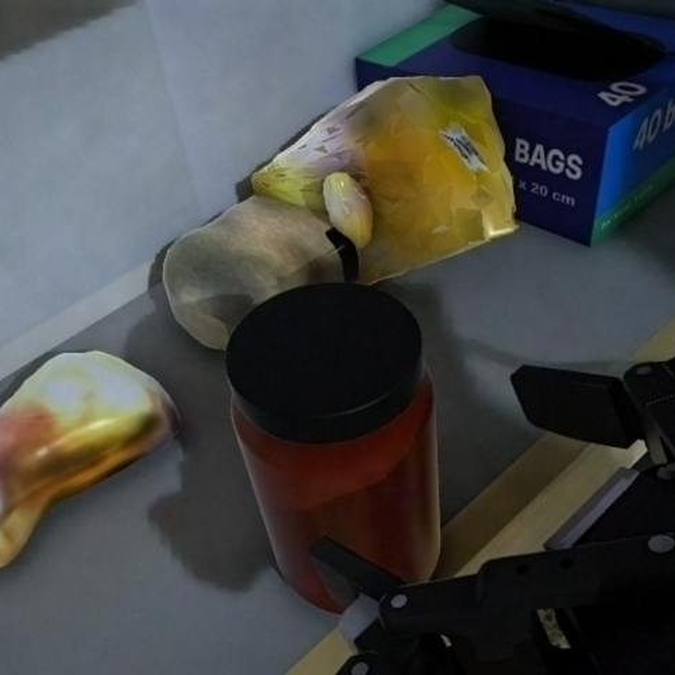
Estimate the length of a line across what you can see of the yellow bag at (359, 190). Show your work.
True span: about 20.6 cm
Endpoints: (163, 270), (500, 134)
Span in pixels = sqrt((500 - 163)^2 + (270 - 134)^2) = 363 px
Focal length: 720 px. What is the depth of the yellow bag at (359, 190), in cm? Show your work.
Distance from the camera = focal length * true span / span in pixels = 720 * 20.6 / 363 = 40.9 cm
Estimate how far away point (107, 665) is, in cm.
29.9
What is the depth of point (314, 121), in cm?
51.1
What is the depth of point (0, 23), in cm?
35.4
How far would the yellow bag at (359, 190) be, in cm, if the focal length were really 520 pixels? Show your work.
Distance from the camera = focal length * true span / span in pixels = 520 * 20.6 / 363 = 29.5 cm
